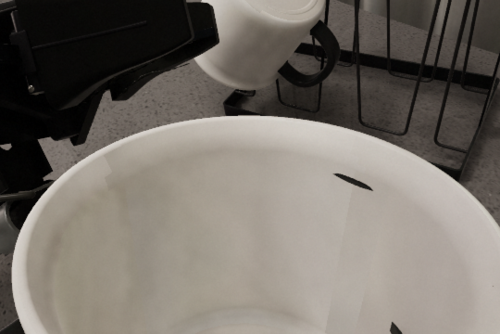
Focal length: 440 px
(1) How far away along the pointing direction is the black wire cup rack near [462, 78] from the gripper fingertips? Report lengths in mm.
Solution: 307 mm.
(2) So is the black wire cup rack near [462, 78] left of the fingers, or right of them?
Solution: Right.
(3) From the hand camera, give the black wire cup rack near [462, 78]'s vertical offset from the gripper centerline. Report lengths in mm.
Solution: 18 mm up.
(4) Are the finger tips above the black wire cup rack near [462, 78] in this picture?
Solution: No.
